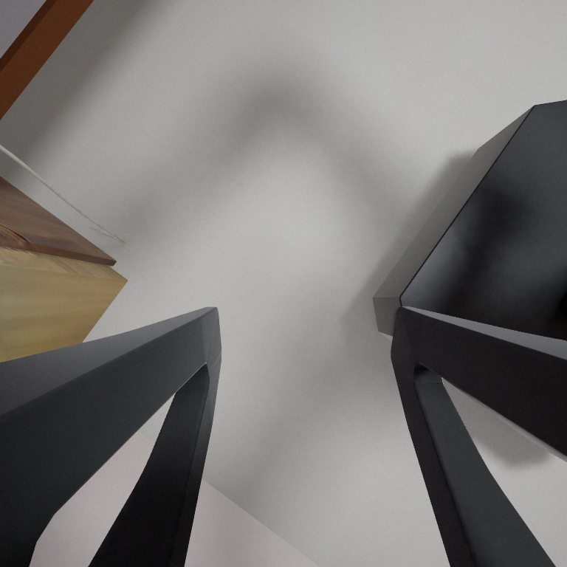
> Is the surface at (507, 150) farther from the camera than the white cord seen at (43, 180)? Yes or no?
Yes
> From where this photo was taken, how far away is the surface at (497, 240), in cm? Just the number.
70.4
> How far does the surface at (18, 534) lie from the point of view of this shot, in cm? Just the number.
2.4
